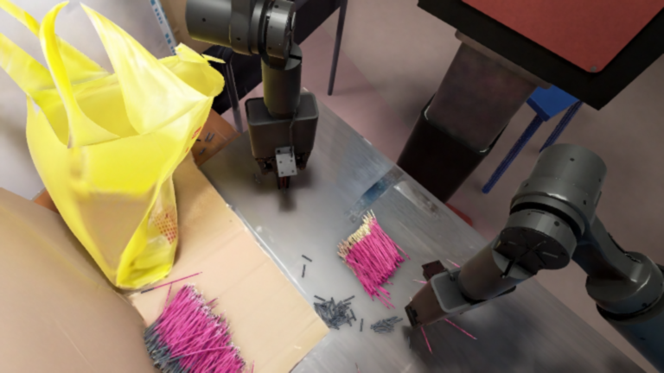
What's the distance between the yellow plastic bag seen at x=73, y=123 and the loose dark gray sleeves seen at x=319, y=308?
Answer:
Roughly 43.5 cm in a straight line.
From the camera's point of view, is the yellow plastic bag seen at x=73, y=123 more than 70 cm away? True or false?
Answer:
False
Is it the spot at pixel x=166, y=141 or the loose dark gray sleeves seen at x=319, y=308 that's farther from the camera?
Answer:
That would be the loose dark gray sleeves seen at x=319, y=308.
